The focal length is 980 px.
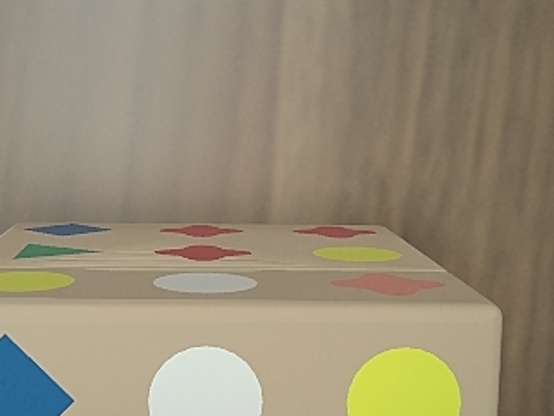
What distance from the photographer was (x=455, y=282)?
0.340 feet

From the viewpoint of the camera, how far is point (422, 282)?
0.103m

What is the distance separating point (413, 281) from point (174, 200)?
0.052 metres

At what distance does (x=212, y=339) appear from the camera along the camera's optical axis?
0.091 meters

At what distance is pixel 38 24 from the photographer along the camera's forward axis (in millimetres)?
141

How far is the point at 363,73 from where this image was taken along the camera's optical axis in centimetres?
14.6

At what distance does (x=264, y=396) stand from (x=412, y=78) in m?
0.069

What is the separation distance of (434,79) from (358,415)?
0.068 m

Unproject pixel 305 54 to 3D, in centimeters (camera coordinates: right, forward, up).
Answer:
(0.4, 14.5, 2.2)

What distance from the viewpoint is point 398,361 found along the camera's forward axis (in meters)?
0.093

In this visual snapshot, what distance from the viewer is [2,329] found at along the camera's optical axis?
89 mm

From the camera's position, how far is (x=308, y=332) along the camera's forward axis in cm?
9.2

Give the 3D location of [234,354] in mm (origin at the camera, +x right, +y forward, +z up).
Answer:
(-4, 92, -14)

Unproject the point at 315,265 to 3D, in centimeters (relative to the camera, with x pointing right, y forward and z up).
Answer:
(0.4, 11.2, -0.7)

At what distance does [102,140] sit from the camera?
14.4cm

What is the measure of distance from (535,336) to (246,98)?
0.187 ft
